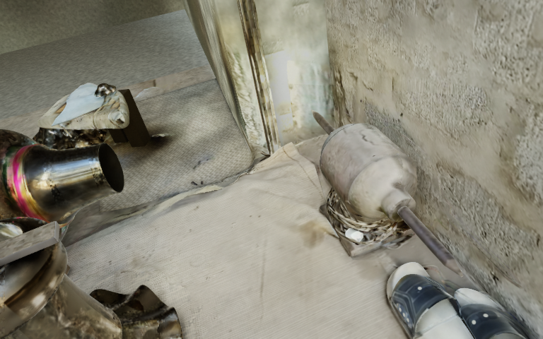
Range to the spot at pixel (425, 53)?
62.4 cm
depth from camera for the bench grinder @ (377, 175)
65.7 cm
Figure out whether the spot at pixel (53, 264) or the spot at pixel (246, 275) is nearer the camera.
the spot at pixel (53, 264)
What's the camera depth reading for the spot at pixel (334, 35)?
97.9 cm
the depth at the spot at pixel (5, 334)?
43.6 cm
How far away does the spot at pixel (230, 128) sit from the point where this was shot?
139.7 cm
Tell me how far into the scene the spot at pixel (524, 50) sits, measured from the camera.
43.9 cm
